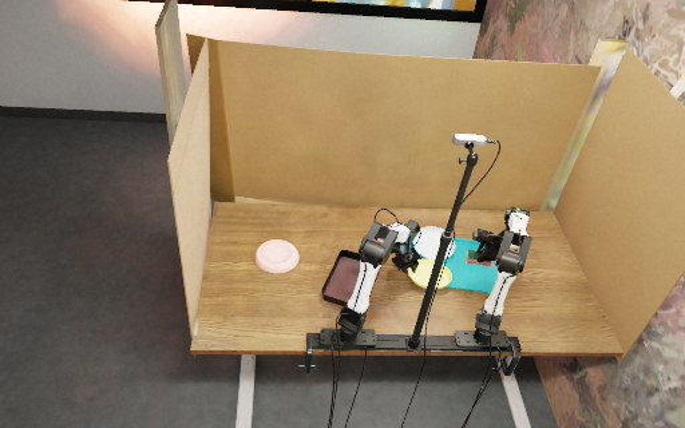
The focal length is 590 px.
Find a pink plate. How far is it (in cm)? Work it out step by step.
Pixel: (280, 260)
Edge pixels: (254, 256), (299, 256)
Size in pixels = 299 - 254 = 45 px
True size ≈ 18.5 cm
Depth = focal length × true size / size in pixels = 590 × 18.5 / 45 = 242.6 cm
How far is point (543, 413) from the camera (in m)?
2.83
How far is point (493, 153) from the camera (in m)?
2.57
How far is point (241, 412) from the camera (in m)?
2.67
